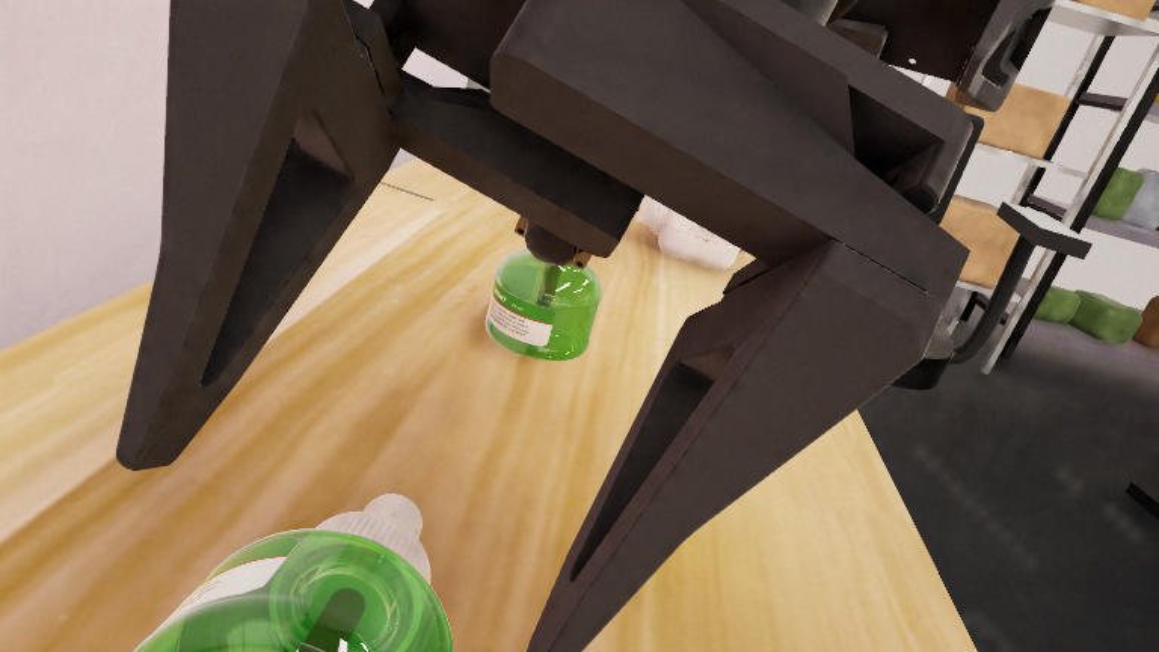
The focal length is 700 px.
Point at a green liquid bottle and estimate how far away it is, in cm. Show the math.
Pixel: (565, 305)
Endpoints: (492, 293), (594, 321)
Size in the image = √((594 − 492)² + (321 − 293)²) = 106 px
Actual size ≈ 4.5 cm
Distance = focal length × actual size ÷ size in the image = 700 × 4.5 ÷ 106 = 29.7 cm
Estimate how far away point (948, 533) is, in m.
1.528
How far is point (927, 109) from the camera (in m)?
0.099
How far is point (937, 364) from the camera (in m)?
1.050
